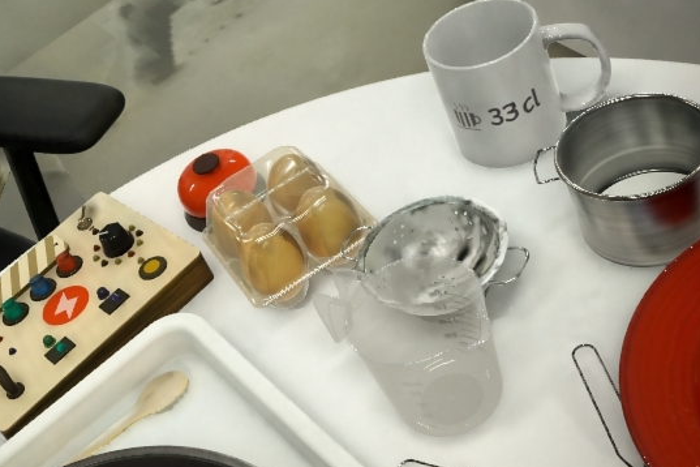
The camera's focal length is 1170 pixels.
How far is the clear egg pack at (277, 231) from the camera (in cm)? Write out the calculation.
Actual size: about 10.5 cm
Edges: (226, 271), (341, 183)
Size in pixels = sqrt((341 - 226)^2 + (271 - 183)^2) = 145 px
Depth = focal length * actual size / size in pixels = 1170 * 10.5 / 145 = 84.7 cm
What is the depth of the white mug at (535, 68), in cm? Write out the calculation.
Actual size: about 11.7 cm
Edges: (442, 103), (604, 43)
Size in pixels = sqrt((604 - 442)^2 + (103 - 43)^2) = 173 px
Depth = focal length * actual size / size in pixels = 1170 * 11.7 / 173 = 79.1 cm
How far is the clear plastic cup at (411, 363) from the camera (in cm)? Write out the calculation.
Actual size: about 10.2 cm
Edges: (392, 262), (425, 434)
Size in pixels = sqrt((425 - 392)^2 + (434 - 262)^2) = 175 px
Depth = focal length * actual size / size in pixels = 1170 * 10.2 / 175 = 68.2 cm
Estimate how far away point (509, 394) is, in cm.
70.3
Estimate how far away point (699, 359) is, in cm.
65.8
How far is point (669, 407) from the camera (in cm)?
63.5
